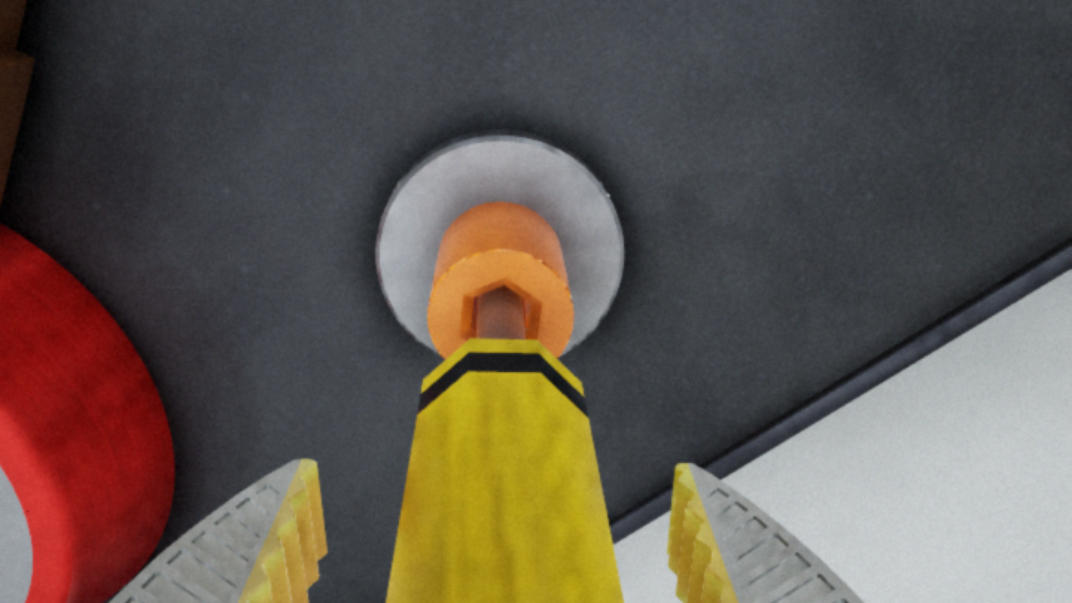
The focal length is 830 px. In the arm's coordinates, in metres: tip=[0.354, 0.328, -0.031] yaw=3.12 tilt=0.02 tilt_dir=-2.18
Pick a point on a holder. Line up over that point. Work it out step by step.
Holder: pixel (441, 219)
Going straight down, the gripper lands at: (497, 441)
Gap right in the image ~ -0.012 m
Gap up in the image ~ 0.012 m
Image right, in the arm's axes = (cos(yaw), sin(yaw)) = (cos(3.12), sin(3.12)) = (-1.000, 0.022)
Image up, in the arm's axes = (-sin(yaw), cos(yaw)) = (-0.022, -1.000)
Move = gap right * image right + gap up * image up = -0.012 * (-1.000, 0.022) + 0.012 * (-0.022, -1.000) = (0.012, -0.012) m
New position = tip + move = (0.354, 0.328) + (0.012, -0.012) = (0.366, 0.316) m
Length of the move = sqrt(0.012**2 + (-0.012)**2) = 0.017 m
Lined up to begin with (within 0.02 m)? 0.017 < 0.02, so yes
